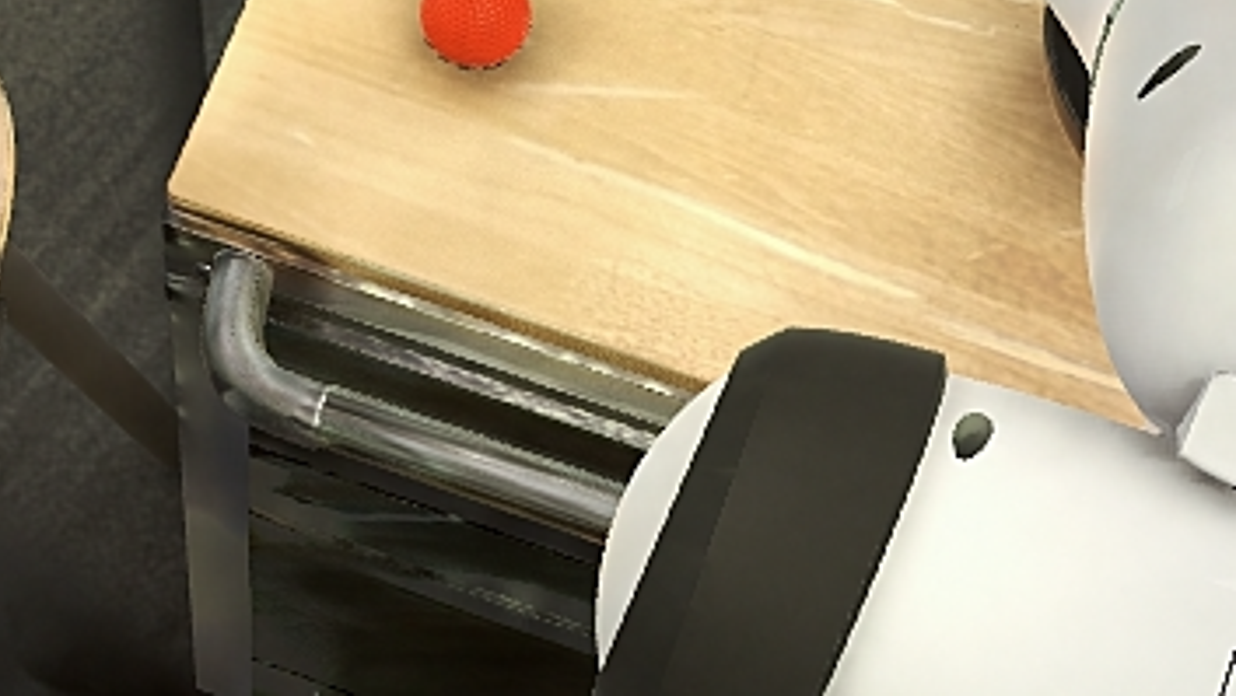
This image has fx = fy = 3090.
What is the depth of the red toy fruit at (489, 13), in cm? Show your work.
Physical size ≈ 4.5 cm
Edge pixels: (421, 13), (532, 13)
Size in pixels = 532 − 421 = 111 px
Depth = focal length × physical size ÷ size in pixels = 3090 × 4.5 ÷ 111 = 125.3 cm
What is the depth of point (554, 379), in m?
1.266
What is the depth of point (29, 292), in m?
1.685
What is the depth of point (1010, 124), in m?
1.274
